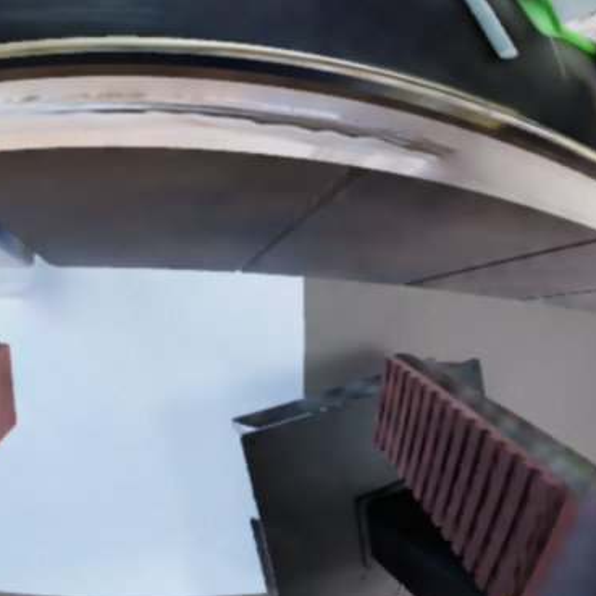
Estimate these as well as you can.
The camera depth at pixel (577, 462) is 1.9 inches.
The range from the camera to the grey handled knife at (504, 49) is 11.7 inches.
From the viewpoint, pixel (270, 464) is farther than the green white knife block at (562, 15) by approximately 18.4 inches.
For pixel (267, 411) versus pixel (587, 467), closer to the camera is pixel (587, 467).
Pixel (315, 406) appears at a camera distance of 40.0 inches.
